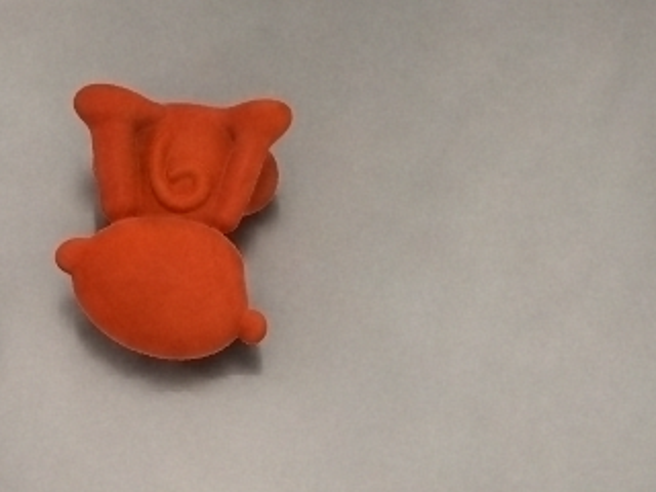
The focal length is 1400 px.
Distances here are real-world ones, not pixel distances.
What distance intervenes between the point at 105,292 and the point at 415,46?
6.47 inches

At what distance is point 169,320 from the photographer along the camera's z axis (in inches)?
15.55

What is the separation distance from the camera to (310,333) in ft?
1.411

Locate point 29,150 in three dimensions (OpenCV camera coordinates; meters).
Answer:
(-0.099, -0.032, 0.461)

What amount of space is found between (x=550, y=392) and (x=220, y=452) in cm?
10.1

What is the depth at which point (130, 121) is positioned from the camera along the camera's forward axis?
421 mm

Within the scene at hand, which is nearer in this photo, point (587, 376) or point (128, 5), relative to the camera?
point (587, 376)

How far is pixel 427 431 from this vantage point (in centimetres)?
41.4

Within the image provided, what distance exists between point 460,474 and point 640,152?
5.54 inches

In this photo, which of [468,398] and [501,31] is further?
[501,31]

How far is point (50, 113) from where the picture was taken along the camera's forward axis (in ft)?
1.544

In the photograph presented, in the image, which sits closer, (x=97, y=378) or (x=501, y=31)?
(x=97, y=378)

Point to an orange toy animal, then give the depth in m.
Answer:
(175,236), 0.402 m

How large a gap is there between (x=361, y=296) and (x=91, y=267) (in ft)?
0.290

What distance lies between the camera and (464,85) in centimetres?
49.3

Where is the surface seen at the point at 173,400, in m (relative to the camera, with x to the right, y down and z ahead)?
(-0.046, 0.046, 0.413)

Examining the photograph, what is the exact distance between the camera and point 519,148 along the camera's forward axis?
479 mm

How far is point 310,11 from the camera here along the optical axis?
507 millimetres
